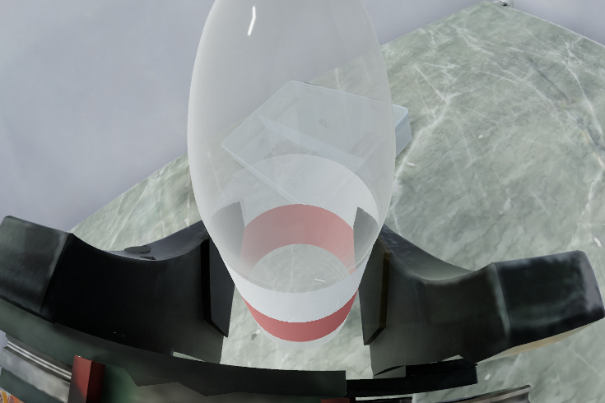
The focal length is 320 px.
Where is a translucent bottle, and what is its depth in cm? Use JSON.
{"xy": [295, 248], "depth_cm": 7.5}
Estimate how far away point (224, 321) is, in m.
0.11
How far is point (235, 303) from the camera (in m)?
0.27
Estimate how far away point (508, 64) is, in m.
0.35
